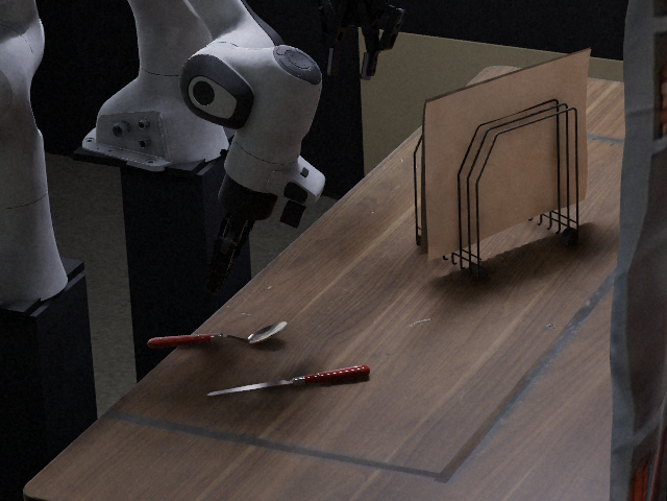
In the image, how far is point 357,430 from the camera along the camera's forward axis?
3939 mm

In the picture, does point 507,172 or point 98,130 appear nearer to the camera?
point 507,172

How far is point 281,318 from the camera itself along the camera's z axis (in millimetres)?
4231

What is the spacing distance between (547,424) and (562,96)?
1.988ft

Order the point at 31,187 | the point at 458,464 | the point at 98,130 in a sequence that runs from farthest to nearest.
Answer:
the point at 98,130 > the point at 31,187 > the point at 458,464

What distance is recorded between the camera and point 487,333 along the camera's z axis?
416.6cm

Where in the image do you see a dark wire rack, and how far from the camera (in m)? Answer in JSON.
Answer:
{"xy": [570, 233], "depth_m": 4.395}

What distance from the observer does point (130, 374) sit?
5991 mm

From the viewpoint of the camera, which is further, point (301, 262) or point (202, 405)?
point (301, 262)

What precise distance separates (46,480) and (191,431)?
0.207 m

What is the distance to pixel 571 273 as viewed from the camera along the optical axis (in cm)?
431.8

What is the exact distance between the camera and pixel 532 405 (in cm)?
397.9

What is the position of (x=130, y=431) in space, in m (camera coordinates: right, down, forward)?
(-0.257, 0.229, 3.962)

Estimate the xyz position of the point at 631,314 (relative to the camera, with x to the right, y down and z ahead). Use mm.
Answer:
(330, 71, 3467)

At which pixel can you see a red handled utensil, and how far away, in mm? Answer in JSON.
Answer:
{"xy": [200, 337], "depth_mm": 4164}

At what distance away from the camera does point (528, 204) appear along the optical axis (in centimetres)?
439.0

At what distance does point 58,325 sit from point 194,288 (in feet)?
1.538

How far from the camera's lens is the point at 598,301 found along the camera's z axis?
423.8 centimetres

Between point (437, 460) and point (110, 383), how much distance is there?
7.121 ft
